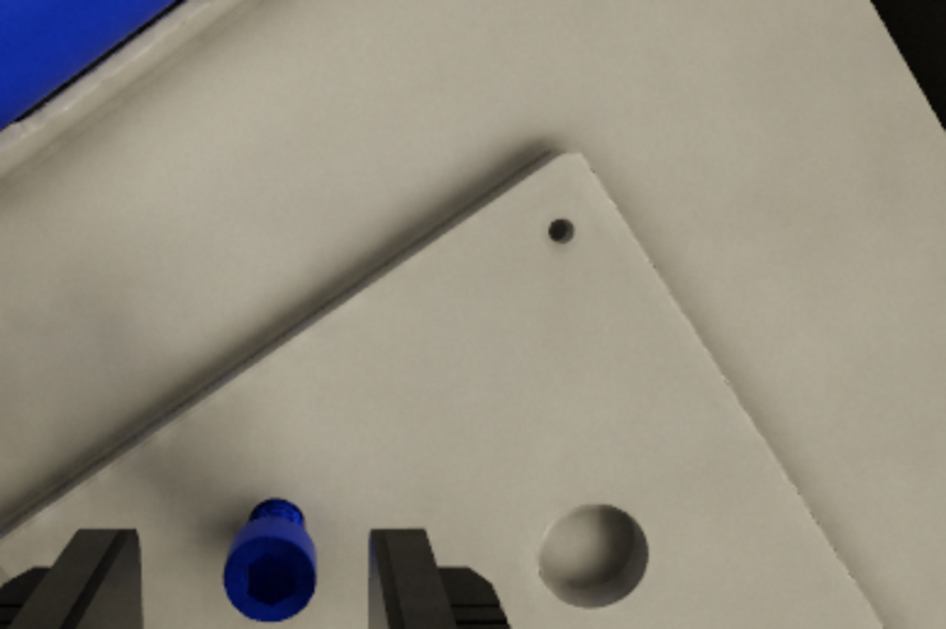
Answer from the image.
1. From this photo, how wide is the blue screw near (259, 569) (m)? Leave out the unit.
0.012
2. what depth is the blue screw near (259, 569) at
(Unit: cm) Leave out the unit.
14.5
